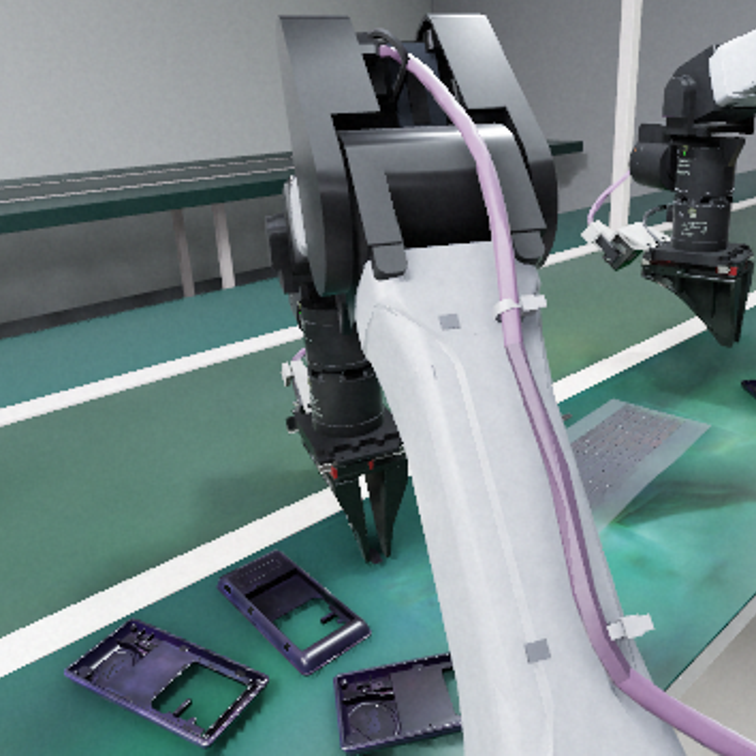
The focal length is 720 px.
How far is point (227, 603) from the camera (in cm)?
53.1
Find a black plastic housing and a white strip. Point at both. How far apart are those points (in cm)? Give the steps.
Black plastic housing: pixel (244, 588), depth: about 52.9 cm
White strip: pixel (3, 650), depth: about 49.2 cm
Gap across the image: about 15.9 cm
Depth gap = 52.9 - 49.2 = 3.7 cm
Distance = sqrt(gap across the image^2 + depth gap^2) = sqrt(15.9^2 + 3.7^2) = 16.3 cm
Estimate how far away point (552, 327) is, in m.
1.103
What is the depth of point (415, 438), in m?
0.243
